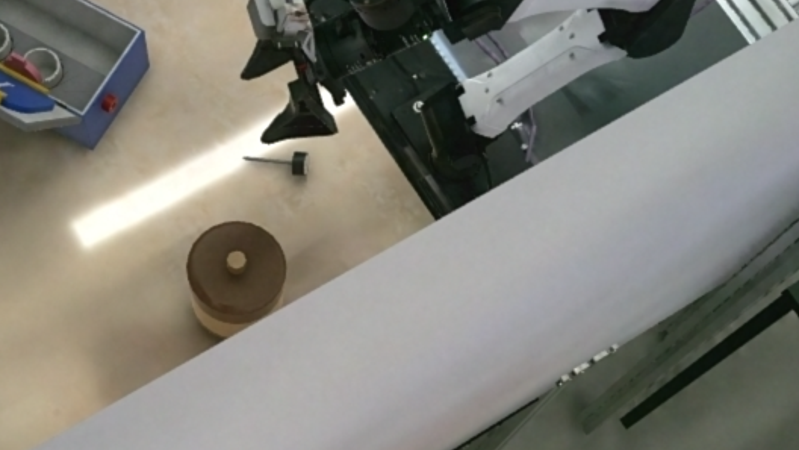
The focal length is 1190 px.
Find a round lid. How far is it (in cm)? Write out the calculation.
Location: (244, 279)
Opposite edges: (186, 268), (285, 268)
Span in pixels = 285 - 186 = 99 px
Real span ≈ 11.3 cm
Depth = focal length × real span / span in pixels = 1190 × 11.3 / 99 = 135.8 cm
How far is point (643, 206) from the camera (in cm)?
76.6
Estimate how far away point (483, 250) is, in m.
0.61
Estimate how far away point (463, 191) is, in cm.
153.4
